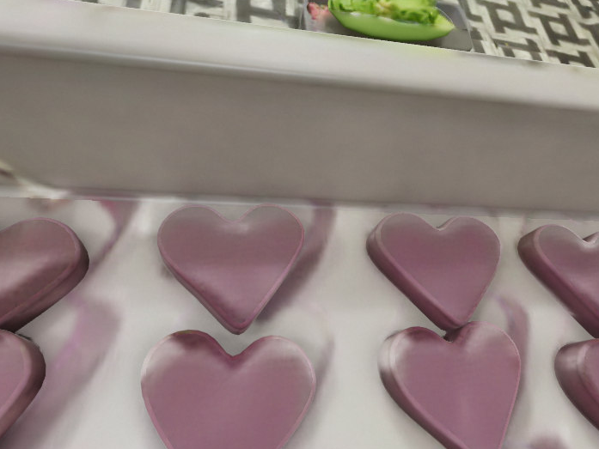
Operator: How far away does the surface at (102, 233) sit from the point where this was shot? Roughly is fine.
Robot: 11 cm
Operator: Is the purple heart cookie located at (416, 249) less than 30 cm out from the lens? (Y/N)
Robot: Y
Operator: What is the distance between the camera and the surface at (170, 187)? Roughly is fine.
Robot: 12 cm
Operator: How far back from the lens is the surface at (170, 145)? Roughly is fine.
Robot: 11 cm
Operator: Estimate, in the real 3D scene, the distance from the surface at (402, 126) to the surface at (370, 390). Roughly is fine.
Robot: 8 cm
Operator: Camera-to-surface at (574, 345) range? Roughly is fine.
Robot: 13 cm
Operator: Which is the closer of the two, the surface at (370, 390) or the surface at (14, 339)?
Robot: The surface at (14, 339)
